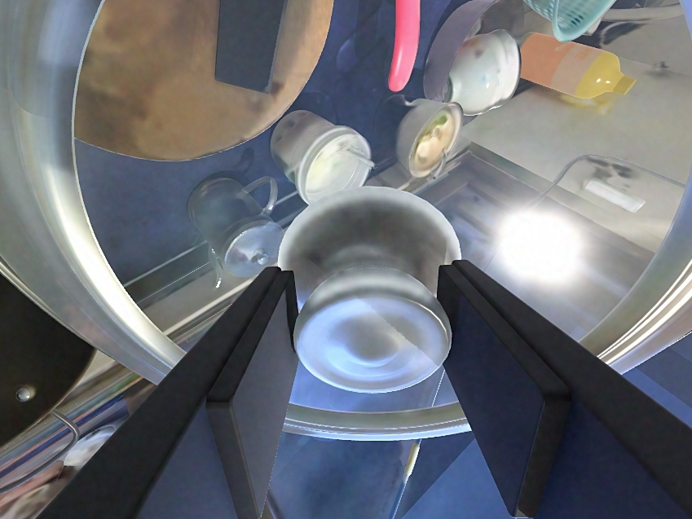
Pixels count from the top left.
(1) Need depth of the surface at (382, 375) from the camera. Tell me briefly.
Solution: Maybe 6.8 centimetres.
(2) What's the difference between how far the surface at (332, 367) is and how far the surface at (265, 376) is from the camera? Tell me briefly.
Solution: Depth difference is 2.2 centimetres.
(3) how far is the surface at (687, 282) from the surface at (265, 376) in real life
Tell me briefly.
Solution: roughly 11.6 centimetres
(4) please estimate depth for the surface at (355, 239)
Tell me briefly.
Solution: The camera is 7.0 centimetres from the surface at (355, 239).
(5) Is the surface at (406, 364) less than 10 centimetres from the camera?
Solution: yes
(6) Compute the depth of the surface at (687, 282) in camera coordinates. Tell me briefly.
Solution: Approximately 8.3 centimetres.
